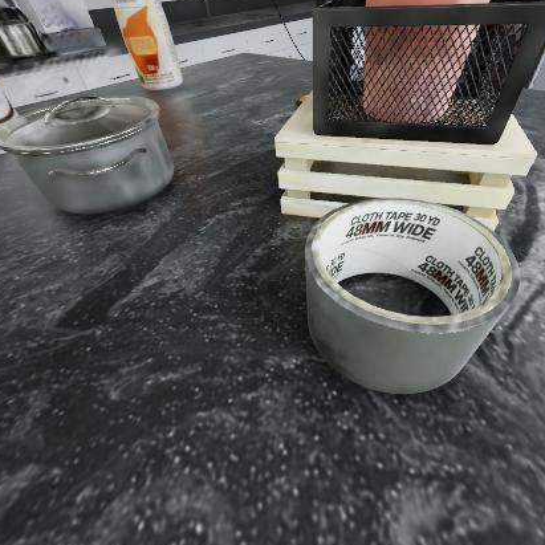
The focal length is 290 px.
**What's your best estimate of how long the black pen holder is?**
Around 110 mm, longest side.

**What's the camera depth reading for the small silver pot at (x=129, y=174)?**
Somewhere near 232 mm.

**Say which is nearer to the lens: the black pen holder or the small wooden crate.**
The closer one is the black pen holder.

